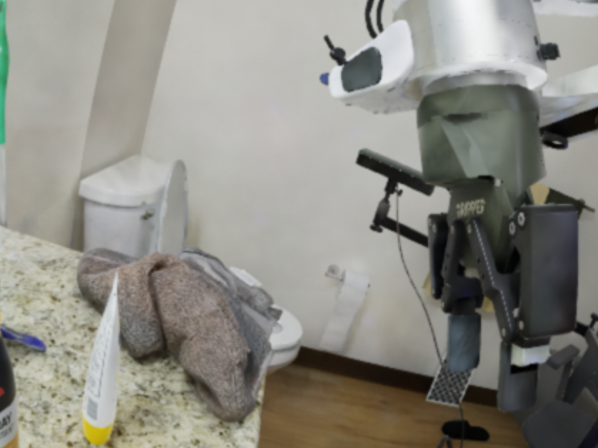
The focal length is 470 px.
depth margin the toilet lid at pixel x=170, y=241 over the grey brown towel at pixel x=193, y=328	0.945 metres.
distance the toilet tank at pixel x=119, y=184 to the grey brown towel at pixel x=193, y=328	0.826 metres.
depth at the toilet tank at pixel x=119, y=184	1.175 metres.
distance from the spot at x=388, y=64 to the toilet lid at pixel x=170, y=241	1.256 metres.
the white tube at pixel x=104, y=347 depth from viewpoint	0.324 metres.
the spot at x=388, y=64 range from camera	0.251 metres.
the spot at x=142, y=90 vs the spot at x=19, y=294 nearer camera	The spot at x=19, y=294.
